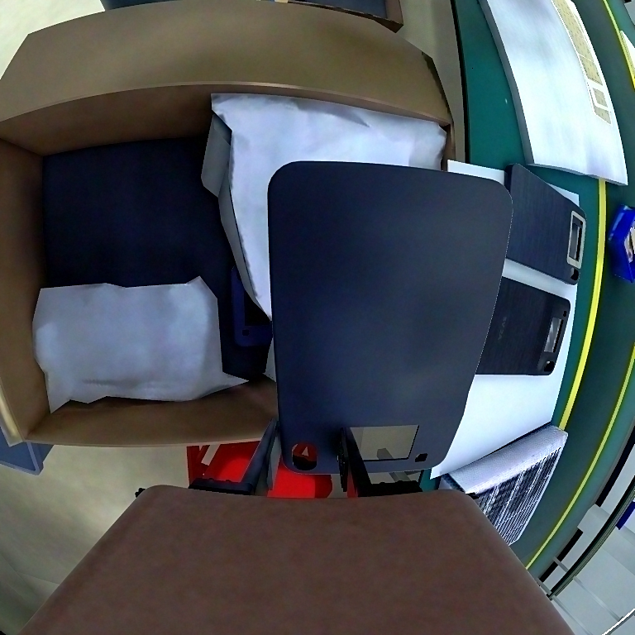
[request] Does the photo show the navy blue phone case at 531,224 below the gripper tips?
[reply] no
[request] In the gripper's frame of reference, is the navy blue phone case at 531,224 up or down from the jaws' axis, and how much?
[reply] up 18.8 centimetres
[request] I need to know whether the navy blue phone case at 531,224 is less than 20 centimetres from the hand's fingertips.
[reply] no
